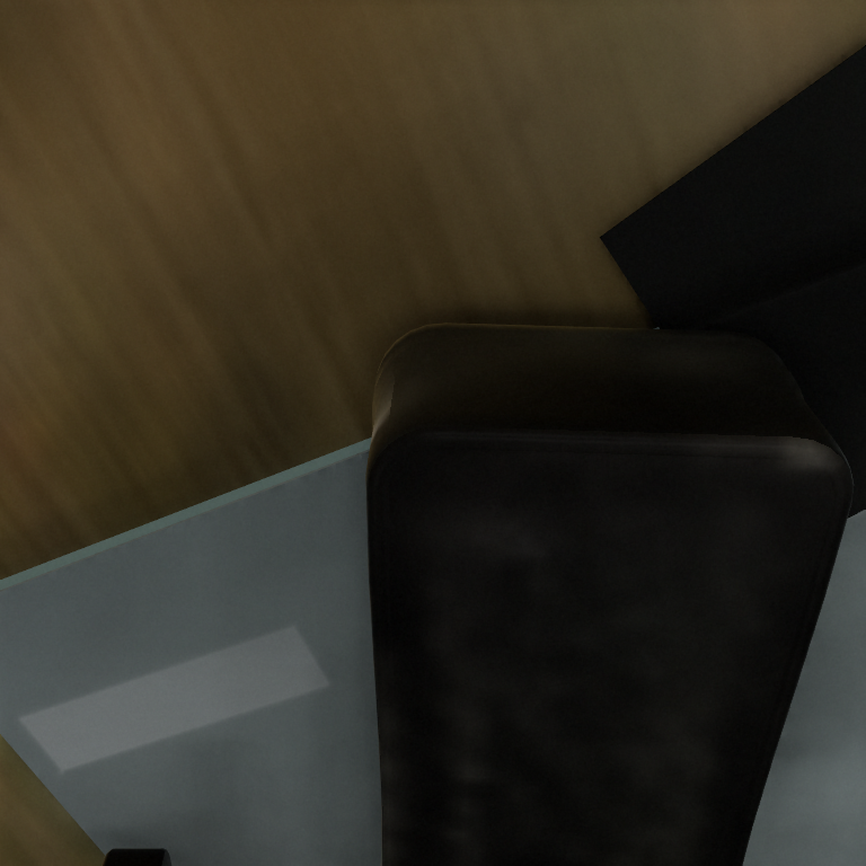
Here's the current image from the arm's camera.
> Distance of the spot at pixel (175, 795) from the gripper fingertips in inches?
2.5
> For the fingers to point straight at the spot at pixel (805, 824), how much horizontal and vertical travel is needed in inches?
2.1 to the right, 1.1 down
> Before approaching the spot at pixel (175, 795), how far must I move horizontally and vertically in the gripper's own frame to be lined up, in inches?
2.2 to the left, 0.9 down
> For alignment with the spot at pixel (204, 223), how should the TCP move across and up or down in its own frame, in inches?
1.6 to the left, 3.0 up
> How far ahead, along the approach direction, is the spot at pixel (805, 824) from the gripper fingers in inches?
0.8
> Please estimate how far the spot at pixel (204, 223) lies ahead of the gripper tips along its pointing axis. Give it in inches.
1.1
